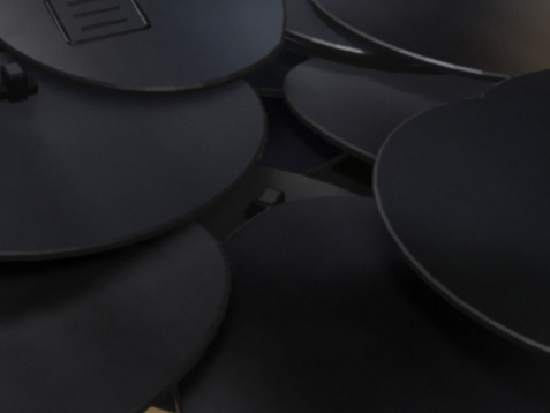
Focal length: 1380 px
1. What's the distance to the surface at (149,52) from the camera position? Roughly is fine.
0.23 m
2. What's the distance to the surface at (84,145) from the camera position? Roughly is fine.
0.21 m
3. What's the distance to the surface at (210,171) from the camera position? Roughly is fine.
0.21 m
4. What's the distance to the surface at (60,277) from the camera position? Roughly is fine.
0.19 m
